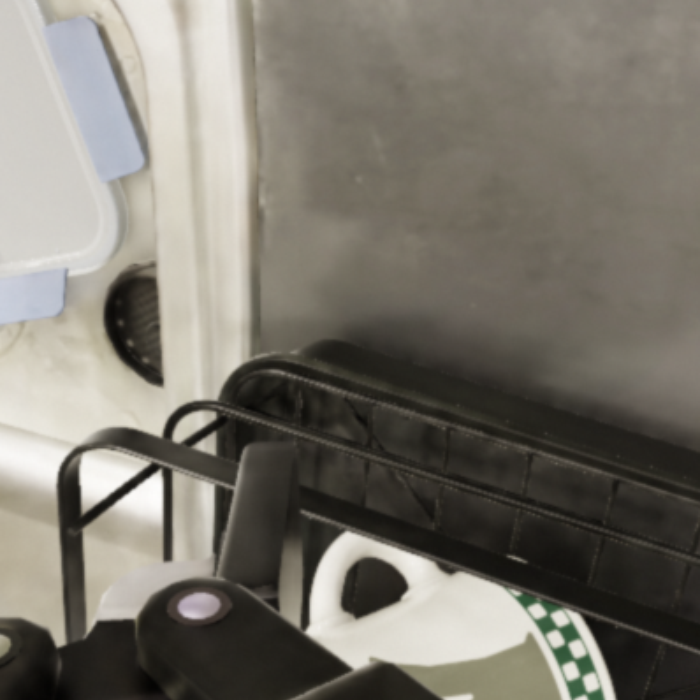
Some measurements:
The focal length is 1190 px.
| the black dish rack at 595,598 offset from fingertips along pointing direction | 106 mm |
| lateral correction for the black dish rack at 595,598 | Right |
